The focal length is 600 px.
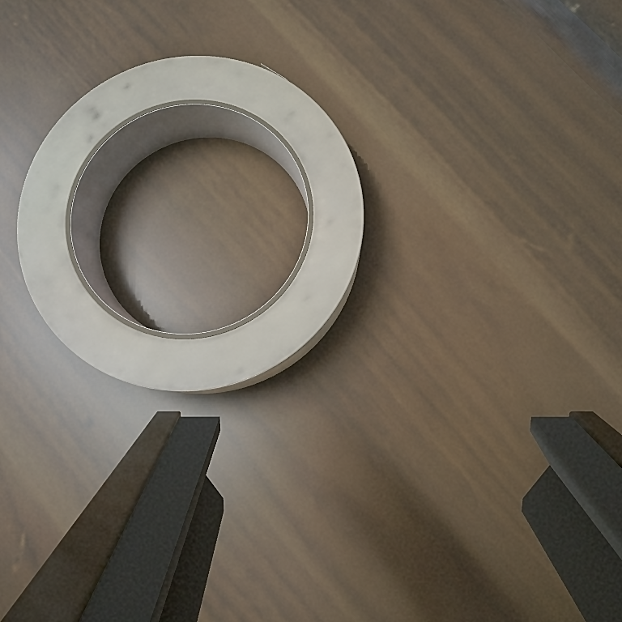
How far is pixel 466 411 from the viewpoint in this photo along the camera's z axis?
0.206 metres

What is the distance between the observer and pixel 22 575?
0.663 ft

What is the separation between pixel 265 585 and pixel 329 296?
0.323 feet

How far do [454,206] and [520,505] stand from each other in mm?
106

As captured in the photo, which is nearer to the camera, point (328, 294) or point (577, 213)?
point (328, 294)

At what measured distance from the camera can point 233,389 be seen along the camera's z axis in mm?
205

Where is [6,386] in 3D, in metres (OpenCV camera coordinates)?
(-0.108, 0.027, 0.213)

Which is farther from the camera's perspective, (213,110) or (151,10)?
(151,10)

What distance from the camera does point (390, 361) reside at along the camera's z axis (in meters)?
0.210

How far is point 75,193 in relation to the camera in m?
0.198

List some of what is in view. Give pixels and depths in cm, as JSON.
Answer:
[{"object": "cream tape roll", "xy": [279, 334], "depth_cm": 18.8}]

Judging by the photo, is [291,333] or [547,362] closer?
[291,333]

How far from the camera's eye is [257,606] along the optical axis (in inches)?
7.79

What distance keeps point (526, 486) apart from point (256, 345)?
4.04 inches

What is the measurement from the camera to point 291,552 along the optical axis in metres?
0.200

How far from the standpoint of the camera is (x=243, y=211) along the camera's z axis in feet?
0.724

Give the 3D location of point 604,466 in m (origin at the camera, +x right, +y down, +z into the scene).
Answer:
(0.046, 0.024, 0.094)

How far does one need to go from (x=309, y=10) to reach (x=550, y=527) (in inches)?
8.08
